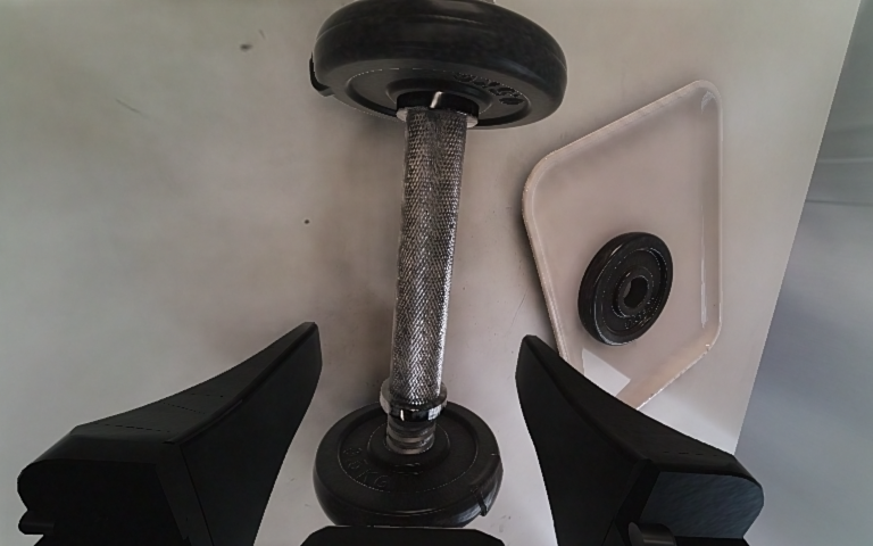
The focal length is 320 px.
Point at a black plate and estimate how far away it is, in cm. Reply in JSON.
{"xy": [522, 85], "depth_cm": 10.0}
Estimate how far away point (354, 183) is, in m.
0.170
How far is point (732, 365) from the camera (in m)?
0.398
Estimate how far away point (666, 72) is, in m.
0.236
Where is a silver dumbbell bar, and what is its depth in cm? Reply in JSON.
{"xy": [416, 358], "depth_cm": 14.3}
